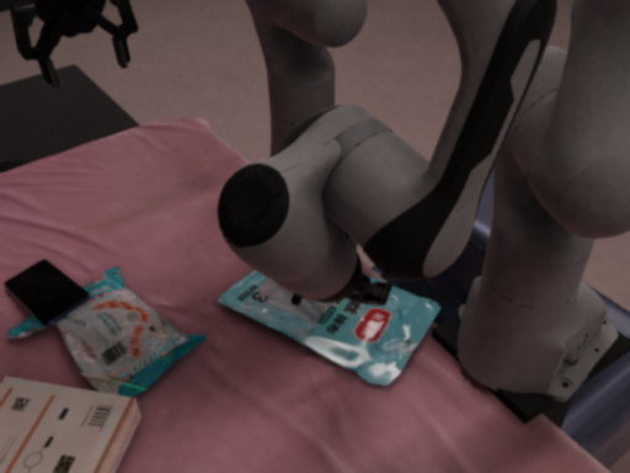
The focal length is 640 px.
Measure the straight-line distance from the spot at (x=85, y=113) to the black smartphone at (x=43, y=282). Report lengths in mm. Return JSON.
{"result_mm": 1194}
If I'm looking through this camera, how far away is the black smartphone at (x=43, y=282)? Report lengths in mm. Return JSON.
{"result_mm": 967}
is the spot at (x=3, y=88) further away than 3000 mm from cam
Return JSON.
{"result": false}
